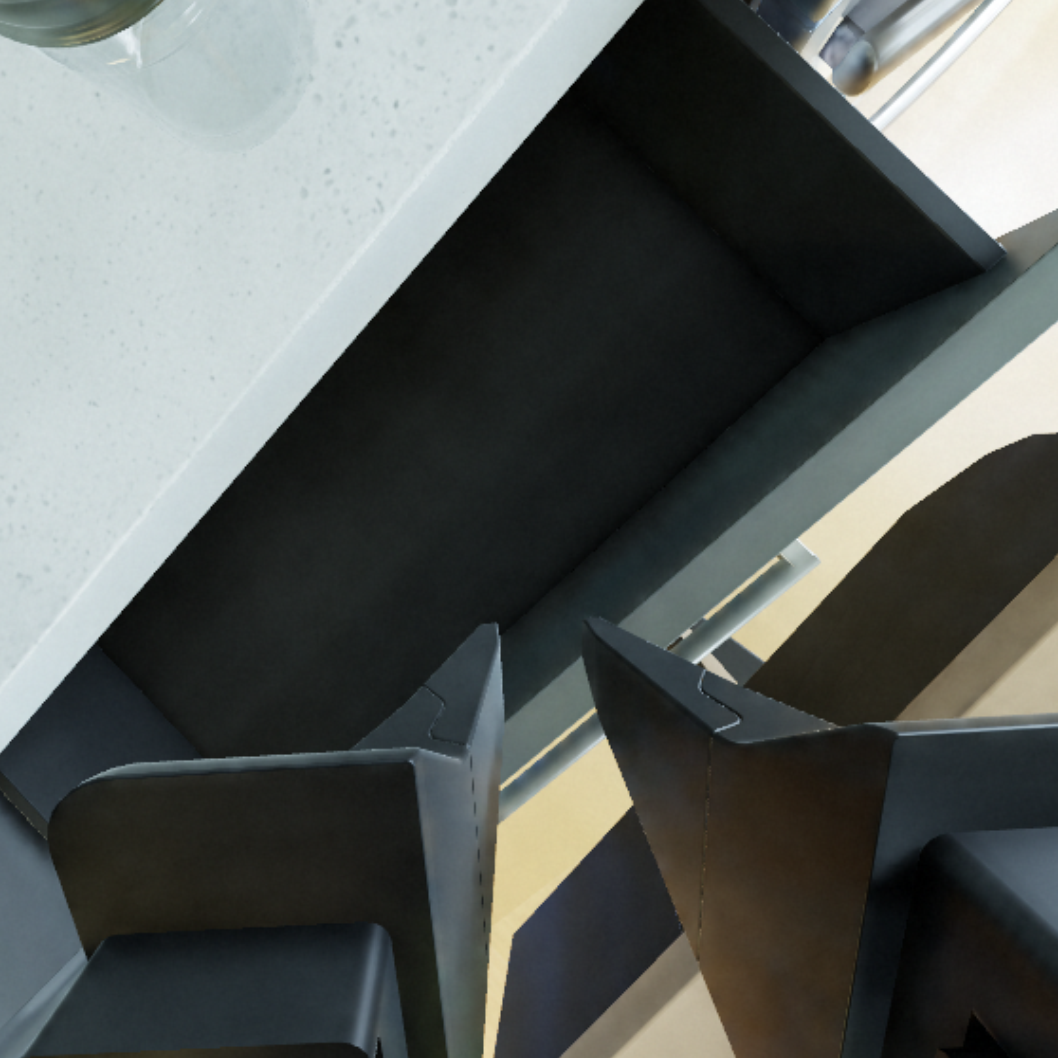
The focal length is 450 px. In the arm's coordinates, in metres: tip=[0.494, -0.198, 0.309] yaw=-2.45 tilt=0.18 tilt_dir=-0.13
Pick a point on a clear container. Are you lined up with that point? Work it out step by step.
Clear container: at (247, 31)
Where the gripper would land: (540, 519)
Gap right in the image ≈ -0.072 m
Gap up in the image ≈ 0.167 m
Image right, in the arm's axes = (cos(yaw), sin(yaw)) = (cos(-2.45), sin(-2.45)) = (-0.770, -0.638)
Image up, in the arm's axes = (-sin(yaw), cos(yaw)) = (0.638, -0.770)
Move = gap right × image right + gap up × image up = -0.072 × (-0.770, -0.638) + 0.167 × (0.638, -0.770) = (0.162, -0.083) m
Target = tip + move = (0.494, -0.198) + (0.162, -0.083) = (0.656, -0.281) m
Length of the move = √(0.162² + (-0.083)²) = 0.182 m
Lined up (within 0.02 m)? 0.182 ≥ 0.02, so no
